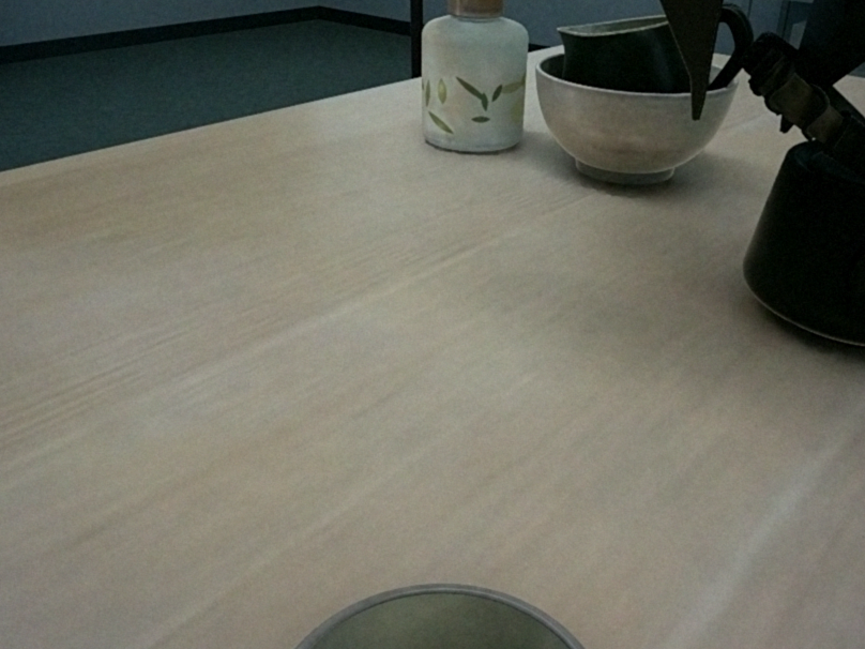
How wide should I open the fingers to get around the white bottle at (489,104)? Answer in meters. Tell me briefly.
Around 0.066 metres, I'd say.
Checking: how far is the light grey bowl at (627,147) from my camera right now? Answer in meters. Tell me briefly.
Somewhere near 0.458 metres.
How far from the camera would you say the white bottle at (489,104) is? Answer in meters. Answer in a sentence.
The camera is 0.517 metres from the white bottle at (489,104).
